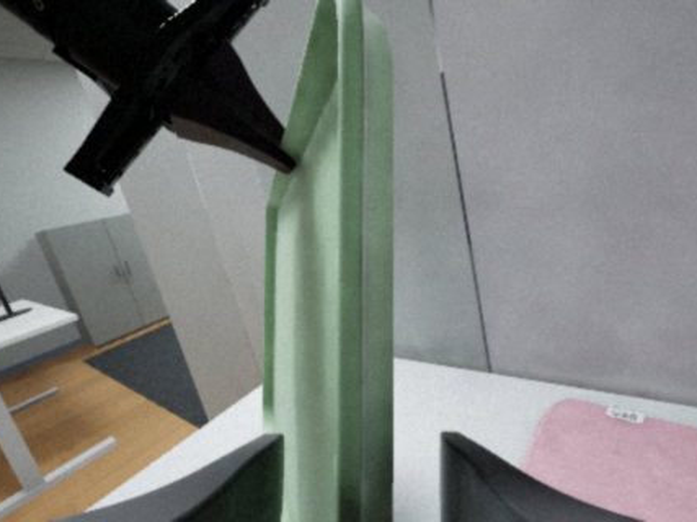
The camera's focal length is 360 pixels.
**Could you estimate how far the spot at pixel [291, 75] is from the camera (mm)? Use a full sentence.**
From the viewpoint of this photo, the spot at pixel [291, 75] is 596 mm away.

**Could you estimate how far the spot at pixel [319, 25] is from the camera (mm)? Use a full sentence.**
From the viewpoint of this photo, the spot at pixel [319, 25] is 115 mm away.

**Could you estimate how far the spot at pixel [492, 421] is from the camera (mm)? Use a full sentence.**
From the viewpoint of this photo, the spot at pixel [492, 421] is 436 mm away.

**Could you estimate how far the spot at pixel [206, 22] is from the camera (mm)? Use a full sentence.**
From the viewpoint of this photo, the spot at pixel [206, 22] is 212 mm away.

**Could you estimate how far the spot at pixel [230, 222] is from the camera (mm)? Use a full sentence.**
From the viewpoint of this photo, the spot at pixel [230, 222] is 936 mm away.

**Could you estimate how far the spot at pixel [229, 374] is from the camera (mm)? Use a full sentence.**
From the viewpoint of this photo, the spot at pixel [229, 374] is 1277 mm away.

